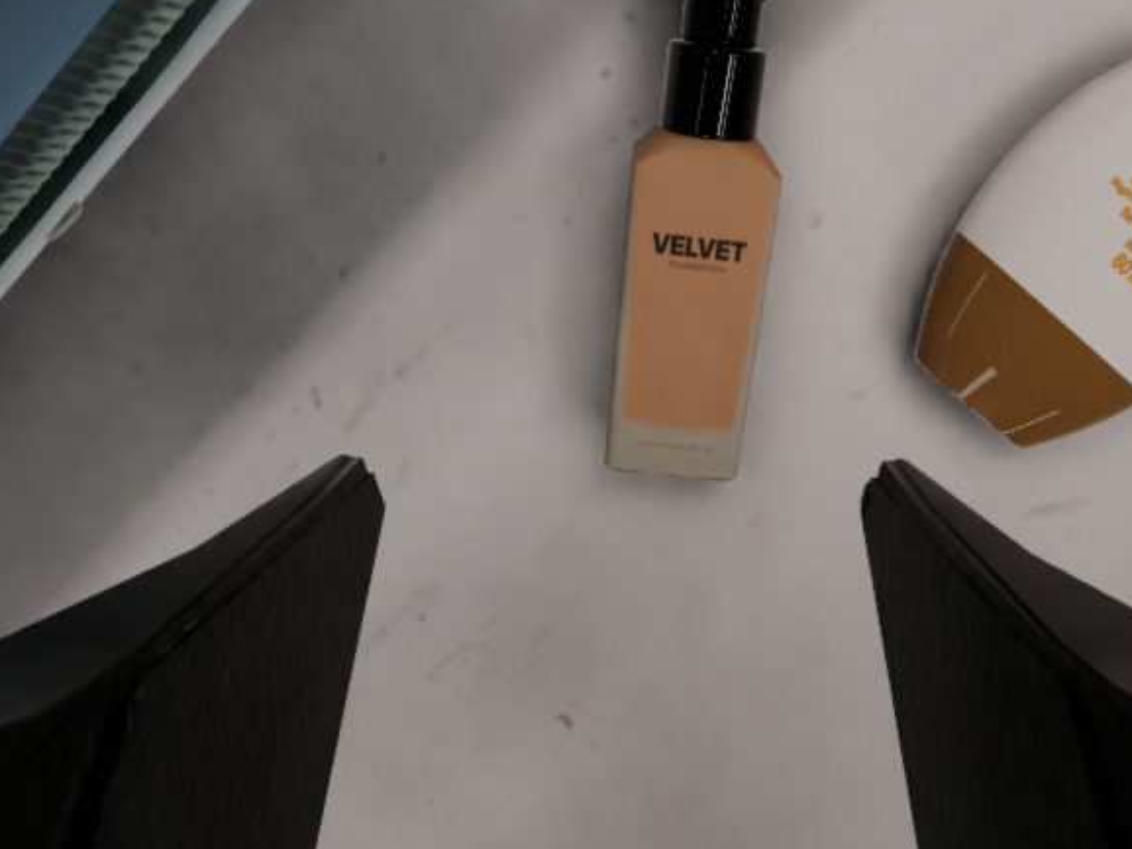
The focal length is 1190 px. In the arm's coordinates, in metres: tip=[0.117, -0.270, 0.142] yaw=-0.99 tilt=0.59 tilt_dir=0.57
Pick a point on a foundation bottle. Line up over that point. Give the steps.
Foundation bottle: pixel (701, 361)
Spot straight below the gripper: (625, 279)
Gap right in the picture ≈ 0.016 m
Gap up in the picture ≈ -0.016 m
Picture right, in the arm's axes = (cos(yaw), sin(yaw)) = (cos(-0.99), sin(-0.99)) = (0.549, -0.836)
Picture up, in the arm's axes = (-sin(yaw), cos(yaw)) = (0.836, 0.549)
Move = gap right · picture right + gap up · picture up = 0.016 · (0.549, -0.836) + (-0.016) · (0.836, 0.549) = (-0.005, -0.022) m
New position = tip + move = (0.117, -0.270) + (-0.005, -0.022) = (0.112, -0.292) m
Length of the move = √((-0.005)² + (-0.022)²) = 0.023 m
Lined up before moving (within 0.02 m)? 0.023 ≥ 0.02, so no
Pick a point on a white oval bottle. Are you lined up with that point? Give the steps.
White oval bottle: pixel (1127, 202)
Spot straight below the gripper: (625, 279)
Gap right in the picture ≈ 0.097 m
Gap up in the picture ≈ 0.017 m
Picture right, in the arm's axes = (cos(yaw), sin(yaw)) = (cos(-0.99), sin(-0.99)) = (0.549, -0.836)
Picture up, in the arm's axes = (-sin(yaw), cos(yaw)) = (0.836, 0.549)
Move = gap right · picture right + gap up · picture up = 0.097 · (0.549, -0.836) + 0.017 · (0.836, 0.549) = (0.067, -0.072) m
New position = tip + move = (0.117, -0.270) + (0.067, -0.072) = (0.184, -0.342) m
Length of the move = √(0.067² + (-0.072)²) = 0.098 m
Lined up (within 0.02 m)? 0.098 ≥ 0.02, so no
